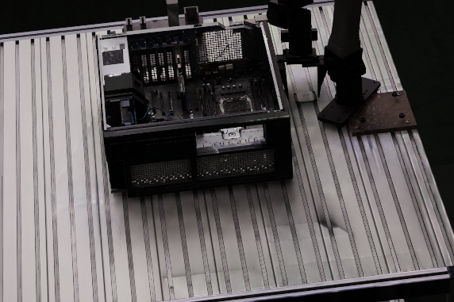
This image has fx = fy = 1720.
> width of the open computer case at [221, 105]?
About 0.42 m.
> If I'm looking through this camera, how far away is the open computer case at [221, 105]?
Estimated at 4.13 m.
